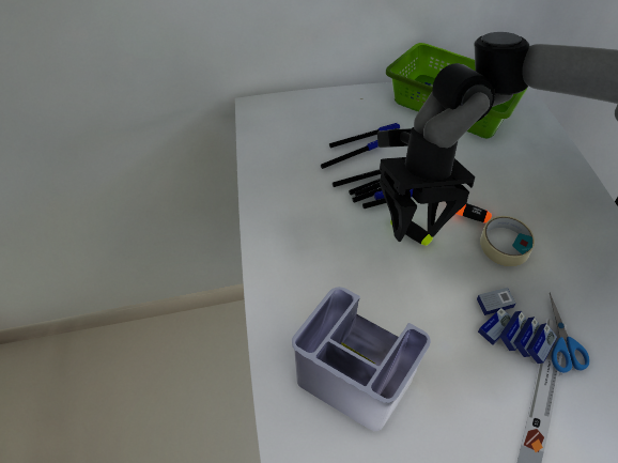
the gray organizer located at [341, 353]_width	141 millimetres
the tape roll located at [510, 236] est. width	84 millimetres
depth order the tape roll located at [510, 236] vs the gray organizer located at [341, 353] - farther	the tape roll
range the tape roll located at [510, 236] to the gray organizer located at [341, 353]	360 millimetres
